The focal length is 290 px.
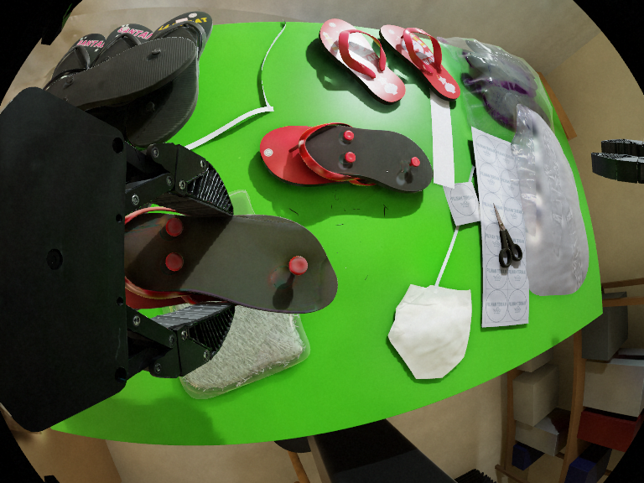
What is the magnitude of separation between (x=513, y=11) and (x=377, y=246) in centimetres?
112.4

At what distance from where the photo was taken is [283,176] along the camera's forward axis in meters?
0.308

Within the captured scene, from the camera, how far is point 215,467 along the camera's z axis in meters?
0.936

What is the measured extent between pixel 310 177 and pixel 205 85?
20.2cm

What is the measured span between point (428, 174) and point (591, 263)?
1.539 ft

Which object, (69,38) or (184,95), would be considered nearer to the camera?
(184,95)

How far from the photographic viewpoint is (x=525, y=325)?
14.10 inches

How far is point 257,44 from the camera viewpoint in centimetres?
35.5

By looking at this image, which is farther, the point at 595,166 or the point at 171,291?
the point at 595,166

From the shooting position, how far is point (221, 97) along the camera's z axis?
0.329 metres

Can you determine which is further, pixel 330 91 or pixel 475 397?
pixel 475 397

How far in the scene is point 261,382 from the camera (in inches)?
11.01

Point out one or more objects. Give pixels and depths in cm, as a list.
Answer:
- white cloth [423, 326]: 31.0 cm
- red flip flop [359, 53]: 36.2 cm

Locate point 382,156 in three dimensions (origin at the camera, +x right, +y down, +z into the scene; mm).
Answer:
(72, -101, 325)

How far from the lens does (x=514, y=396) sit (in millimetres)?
1154

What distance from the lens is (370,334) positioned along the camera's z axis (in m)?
0.312

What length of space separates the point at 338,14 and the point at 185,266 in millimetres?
947

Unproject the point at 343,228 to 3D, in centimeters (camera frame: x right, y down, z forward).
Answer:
(2.4, -1.5, 32.8)
